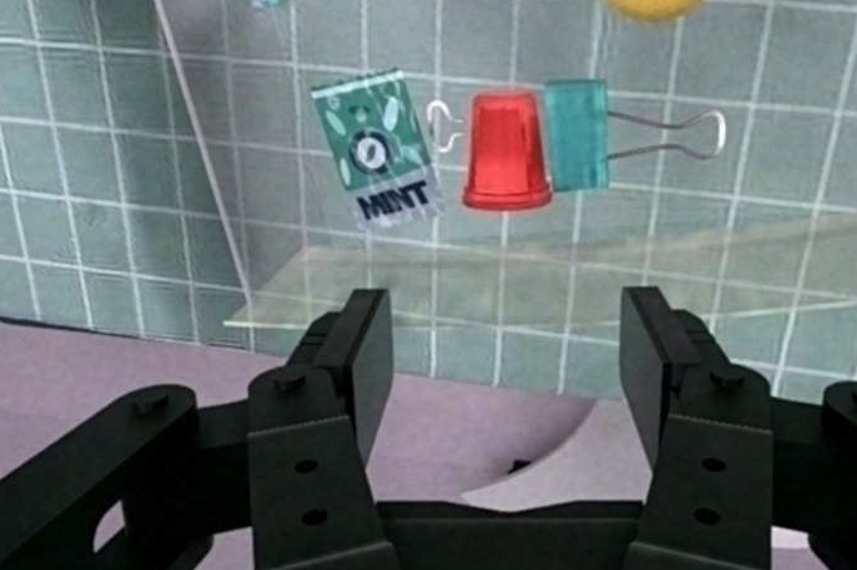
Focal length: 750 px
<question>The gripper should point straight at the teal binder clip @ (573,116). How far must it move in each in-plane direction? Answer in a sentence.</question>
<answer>Move 0.021 m to the right and 0.033 m up to align with the teal binder clip.</answer>
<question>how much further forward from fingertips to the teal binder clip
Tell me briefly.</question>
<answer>0.089 m in the pointing direction.</answer>
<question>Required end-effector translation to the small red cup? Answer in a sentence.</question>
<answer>0.001 m to the left, 0.018 m up and 0.078 m forward to get there.</answer>
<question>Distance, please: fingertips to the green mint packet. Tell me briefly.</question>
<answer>Close to 0.111 m.</answer>
